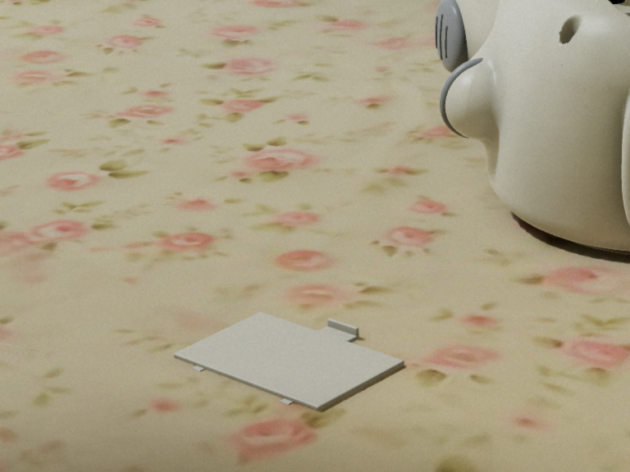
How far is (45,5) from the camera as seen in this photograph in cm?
93.9

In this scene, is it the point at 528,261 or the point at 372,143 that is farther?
the point at 372,143

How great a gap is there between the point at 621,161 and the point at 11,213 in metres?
0.215

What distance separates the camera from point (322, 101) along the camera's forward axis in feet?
2.629

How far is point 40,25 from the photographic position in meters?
0.911

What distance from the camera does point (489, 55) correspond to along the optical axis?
0.661 metres

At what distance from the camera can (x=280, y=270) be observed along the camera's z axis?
0.639 metres

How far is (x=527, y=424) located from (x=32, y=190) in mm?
253

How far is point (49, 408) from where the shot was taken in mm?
554

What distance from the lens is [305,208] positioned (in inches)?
27.12

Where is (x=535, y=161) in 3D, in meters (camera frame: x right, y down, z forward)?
(0.069, -0.024, 0.638)

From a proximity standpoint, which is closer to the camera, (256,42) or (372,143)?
(372,143)

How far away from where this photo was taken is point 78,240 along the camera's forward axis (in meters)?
0.672

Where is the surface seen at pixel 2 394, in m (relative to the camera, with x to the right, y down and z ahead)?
(-0.087, 0.044, 0.563)

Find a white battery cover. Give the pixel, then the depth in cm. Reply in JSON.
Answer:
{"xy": [261, 344], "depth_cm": 58.3}

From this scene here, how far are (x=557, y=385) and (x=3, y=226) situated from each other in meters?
0.222

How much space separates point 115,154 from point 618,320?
23.6 centimetres
